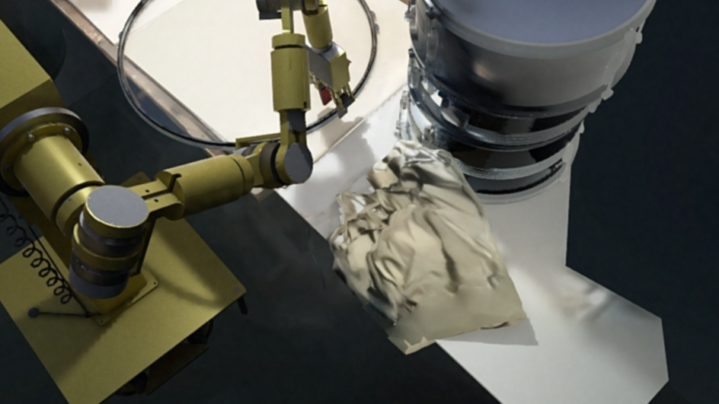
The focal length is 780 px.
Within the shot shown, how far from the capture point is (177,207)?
1.204 m

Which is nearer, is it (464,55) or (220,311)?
(464,55)

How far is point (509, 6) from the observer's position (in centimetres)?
120.9

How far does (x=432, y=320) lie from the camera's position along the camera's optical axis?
1.419 metres

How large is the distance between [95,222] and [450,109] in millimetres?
637

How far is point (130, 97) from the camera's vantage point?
169.8cm

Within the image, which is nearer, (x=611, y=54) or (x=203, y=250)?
(x=611, y=54)

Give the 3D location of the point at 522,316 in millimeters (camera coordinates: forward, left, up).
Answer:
(1396, -288, -203)

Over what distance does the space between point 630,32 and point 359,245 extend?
0.604 m

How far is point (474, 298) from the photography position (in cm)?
140.3

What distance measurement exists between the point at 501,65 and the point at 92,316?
1263 millimetres

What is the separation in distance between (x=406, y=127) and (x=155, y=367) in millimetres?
944

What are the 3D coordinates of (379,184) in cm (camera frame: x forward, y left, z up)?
(157.4, -4.0, 3.5)

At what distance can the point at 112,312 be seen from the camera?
1.944 m

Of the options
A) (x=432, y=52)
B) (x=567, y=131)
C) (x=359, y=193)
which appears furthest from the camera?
(x=359, y=193)

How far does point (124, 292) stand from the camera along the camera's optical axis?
1932 mm

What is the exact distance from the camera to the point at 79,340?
1918mm
